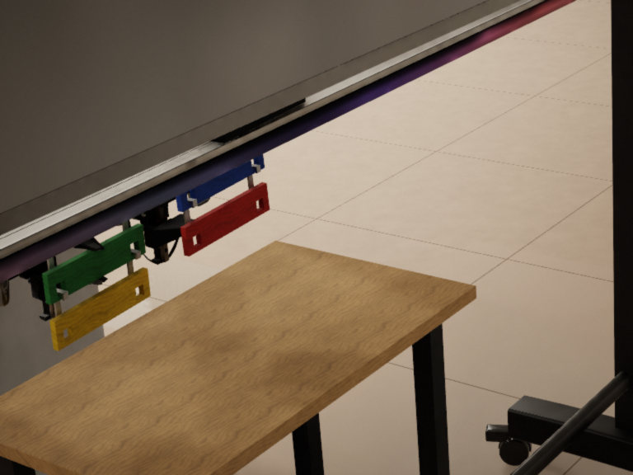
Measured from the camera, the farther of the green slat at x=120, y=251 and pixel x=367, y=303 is pixel x=367, y=303.
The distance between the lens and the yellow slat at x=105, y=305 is 5.5 ft.
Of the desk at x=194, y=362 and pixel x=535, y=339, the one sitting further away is pixel x=535, y=339.
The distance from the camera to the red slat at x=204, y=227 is 5.7 ft.
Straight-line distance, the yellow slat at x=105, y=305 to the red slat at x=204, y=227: 0.5 ft.
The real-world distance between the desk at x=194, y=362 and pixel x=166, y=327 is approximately 0.4 ft.
